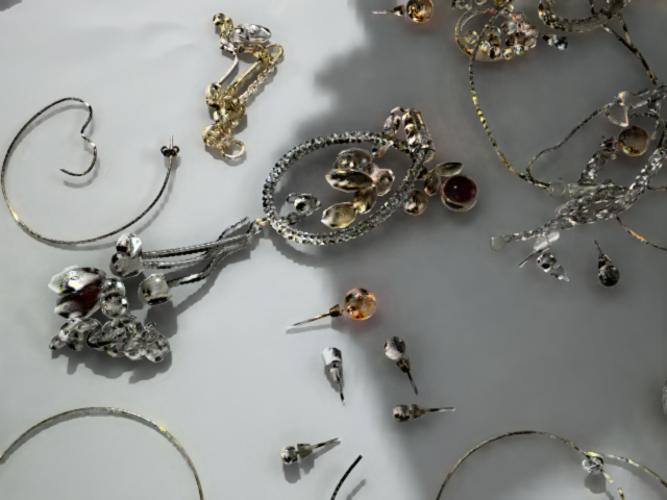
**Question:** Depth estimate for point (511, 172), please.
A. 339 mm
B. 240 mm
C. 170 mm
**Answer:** A.

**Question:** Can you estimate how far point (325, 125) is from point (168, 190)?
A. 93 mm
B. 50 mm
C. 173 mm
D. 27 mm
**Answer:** B.

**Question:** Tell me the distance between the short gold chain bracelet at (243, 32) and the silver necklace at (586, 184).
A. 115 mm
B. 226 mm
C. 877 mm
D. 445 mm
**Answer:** A.

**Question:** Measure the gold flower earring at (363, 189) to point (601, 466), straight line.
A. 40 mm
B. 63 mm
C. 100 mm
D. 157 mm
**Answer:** C.

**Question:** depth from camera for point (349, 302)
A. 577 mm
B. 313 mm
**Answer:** B.

